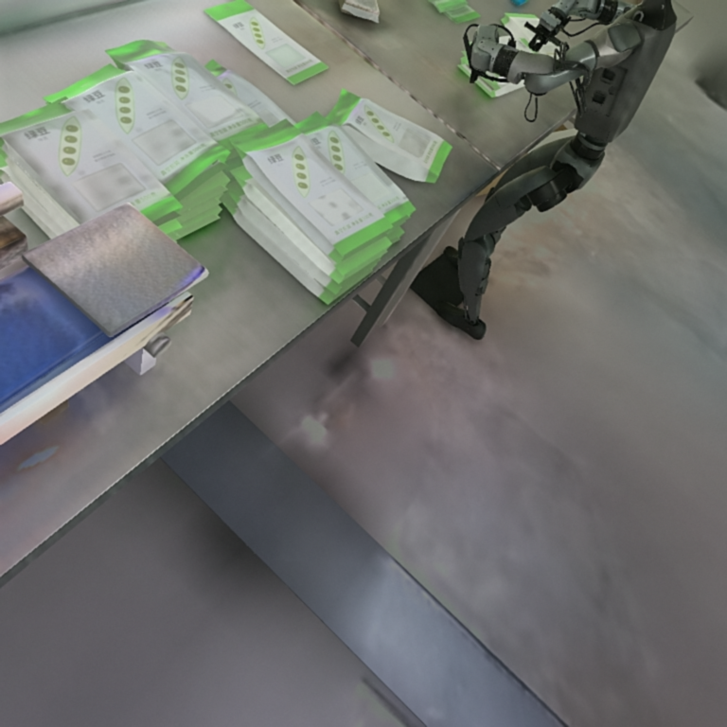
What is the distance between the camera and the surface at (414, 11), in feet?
about 5.6 ft
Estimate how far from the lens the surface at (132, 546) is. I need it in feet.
about 4.8 ft
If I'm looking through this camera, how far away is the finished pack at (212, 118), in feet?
about 3.3 ft
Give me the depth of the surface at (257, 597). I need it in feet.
about 5.0 ft
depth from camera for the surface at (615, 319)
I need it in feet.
about 8.5 ft
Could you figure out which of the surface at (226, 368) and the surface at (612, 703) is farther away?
the surface at (612, 703)
